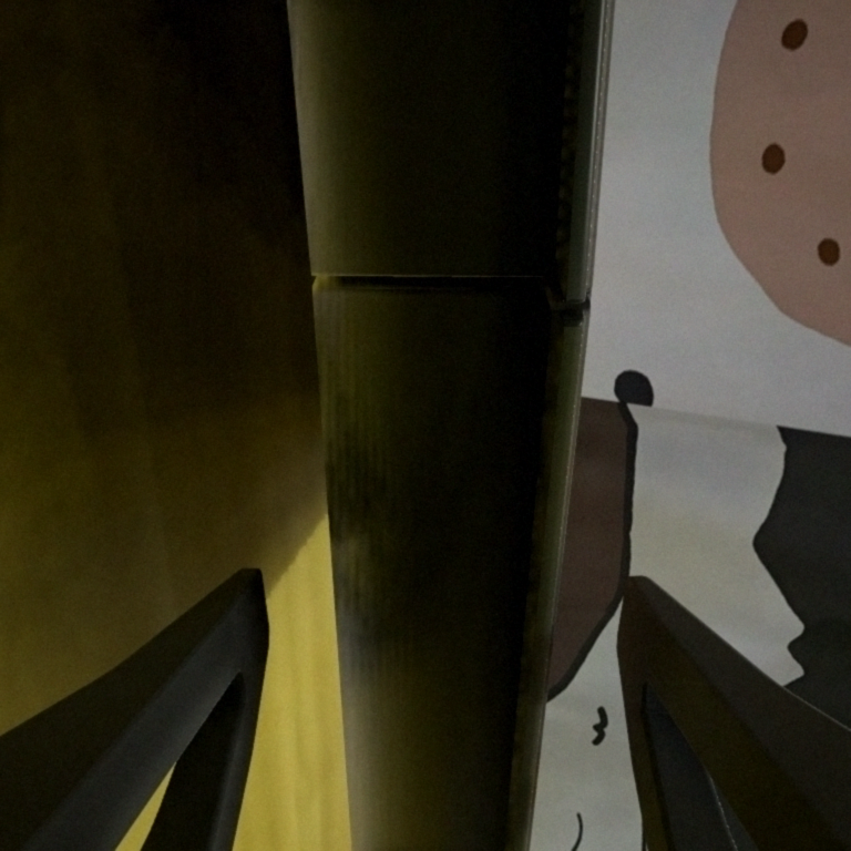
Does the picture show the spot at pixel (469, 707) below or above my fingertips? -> Below.
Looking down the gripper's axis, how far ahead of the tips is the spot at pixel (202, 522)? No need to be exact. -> 10 cm.
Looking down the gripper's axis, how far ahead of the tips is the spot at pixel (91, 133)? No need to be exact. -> 9 cm.
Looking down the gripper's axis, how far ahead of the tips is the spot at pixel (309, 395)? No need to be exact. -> 17 cm.
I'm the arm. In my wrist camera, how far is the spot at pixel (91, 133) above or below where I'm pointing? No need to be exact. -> Up: 5 cm.
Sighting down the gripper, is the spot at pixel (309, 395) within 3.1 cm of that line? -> Nope.
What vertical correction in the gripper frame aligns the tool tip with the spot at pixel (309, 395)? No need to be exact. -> Down: 6 cm.
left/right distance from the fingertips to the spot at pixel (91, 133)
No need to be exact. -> Left: 8 cm.
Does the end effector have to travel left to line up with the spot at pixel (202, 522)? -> Yep.
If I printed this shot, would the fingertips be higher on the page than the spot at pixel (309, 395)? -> Nope.
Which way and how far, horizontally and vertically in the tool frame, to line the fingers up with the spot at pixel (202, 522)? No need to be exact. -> Left: 7 cm, down: 6 cm.
